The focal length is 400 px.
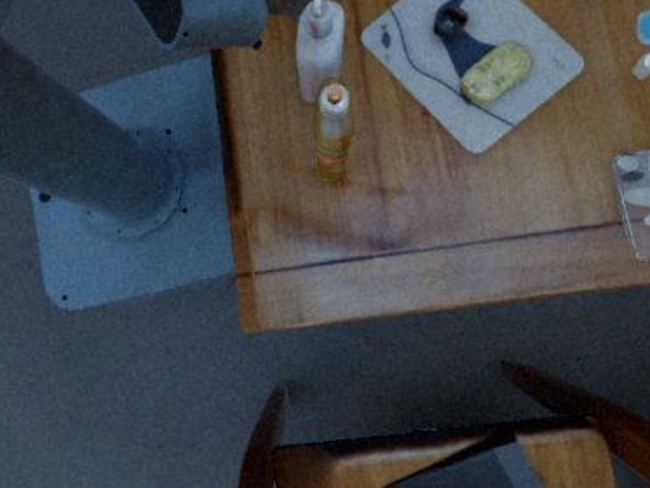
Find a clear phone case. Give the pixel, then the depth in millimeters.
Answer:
[643,197], 619 millimeters

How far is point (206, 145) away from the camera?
33.70 inches

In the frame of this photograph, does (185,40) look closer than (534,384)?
Yes

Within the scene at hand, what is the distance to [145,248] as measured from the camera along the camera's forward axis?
830mm

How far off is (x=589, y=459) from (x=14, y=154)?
985 mm

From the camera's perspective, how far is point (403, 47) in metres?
0.647

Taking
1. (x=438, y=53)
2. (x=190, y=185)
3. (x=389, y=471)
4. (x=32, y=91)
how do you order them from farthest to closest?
(x=190, y=185), (x=389, y=471), (x=438, y=53), (x=32, y=91)

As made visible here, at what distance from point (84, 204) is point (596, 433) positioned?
3.145 ft

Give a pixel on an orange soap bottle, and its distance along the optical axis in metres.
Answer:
(331, 131), 0.451 metres

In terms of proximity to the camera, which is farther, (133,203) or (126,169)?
(133,203)

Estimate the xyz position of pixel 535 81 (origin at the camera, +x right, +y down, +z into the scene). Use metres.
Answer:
(0.297, -0.241, 0.643)

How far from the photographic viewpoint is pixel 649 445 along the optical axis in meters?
0.667

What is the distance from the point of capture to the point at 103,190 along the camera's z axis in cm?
64.2

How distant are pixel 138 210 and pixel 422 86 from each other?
574 mm

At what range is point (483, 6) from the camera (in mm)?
655

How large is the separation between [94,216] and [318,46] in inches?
24.56

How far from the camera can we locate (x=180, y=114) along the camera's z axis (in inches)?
33.98

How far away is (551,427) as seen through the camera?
29.48 inches

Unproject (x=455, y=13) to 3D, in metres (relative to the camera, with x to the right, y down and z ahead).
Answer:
(0.183, -0.345, 0.631)
